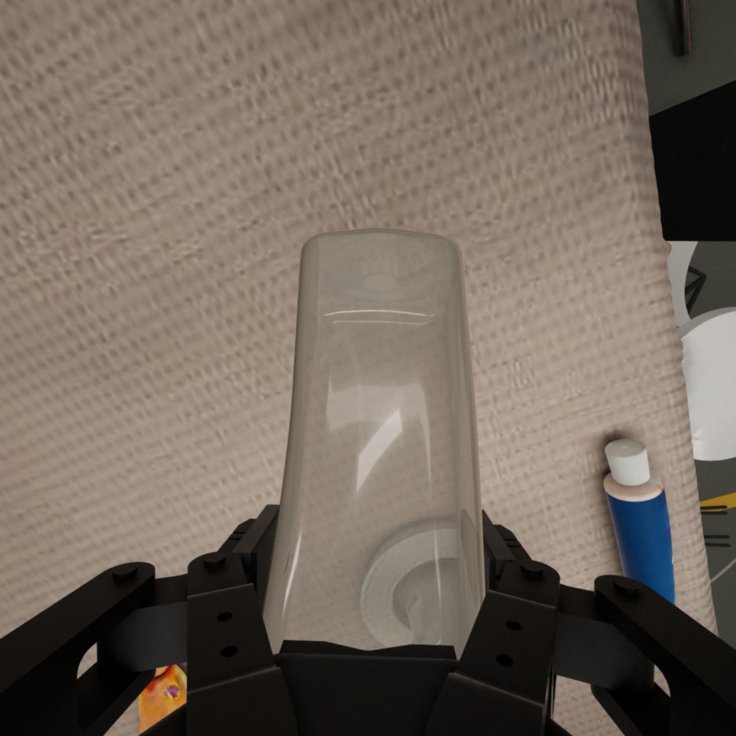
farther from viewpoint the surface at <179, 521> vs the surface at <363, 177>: The surface at <179, 521>.
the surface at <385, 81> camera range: 9.4 in.
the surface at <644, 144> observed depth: 10.0 in.
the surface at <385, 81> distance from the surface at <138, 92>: 5.5 in.
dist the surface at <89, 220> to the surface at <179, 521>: 8.5 in.
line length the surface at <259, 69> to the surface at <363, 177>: 3.2 in.
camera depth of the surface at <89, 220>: 10.1 in.
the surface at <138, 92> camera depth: 9.4 in.
